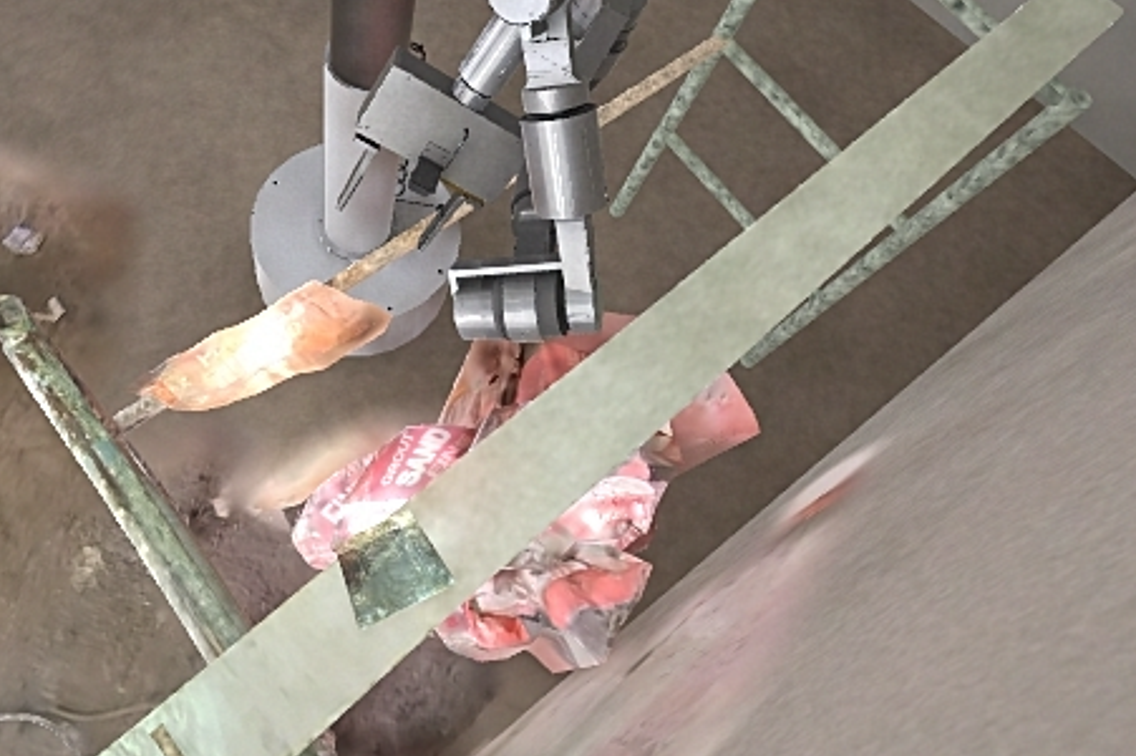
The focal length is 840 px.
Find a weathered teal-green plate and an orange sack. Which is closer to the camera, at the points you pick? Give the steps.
Weathered teal-green plate: pixel (414, 568), depth ≈ 83.2 cm
Orange sack: pixel (298, 331), depth ≈ 137.8 cm
Depths: 83.2 < 137.8
Closer: weathered teal-green plate
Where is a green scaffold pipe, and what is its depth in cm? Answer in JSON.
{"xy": [114, 475], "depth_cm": 86.5}
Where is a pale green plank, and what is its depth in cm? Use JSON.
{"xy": [512, 500], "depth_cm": 87.9}
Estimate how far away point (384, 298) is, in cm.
198.5
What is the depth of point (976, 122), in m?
1.21
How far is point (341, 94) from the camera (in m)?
1.50
